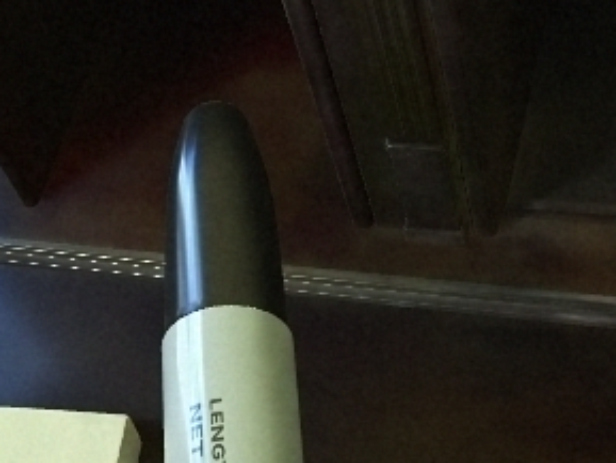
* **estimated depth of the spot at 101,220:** 20.1 in
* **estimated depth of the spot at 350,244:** 19.1 in
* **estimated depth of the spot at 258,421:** 8.5 in
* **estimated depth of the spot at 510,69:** 18.4 in
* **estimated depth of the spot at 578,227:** 18.5 in
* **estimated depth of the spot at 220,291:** 9.0 in
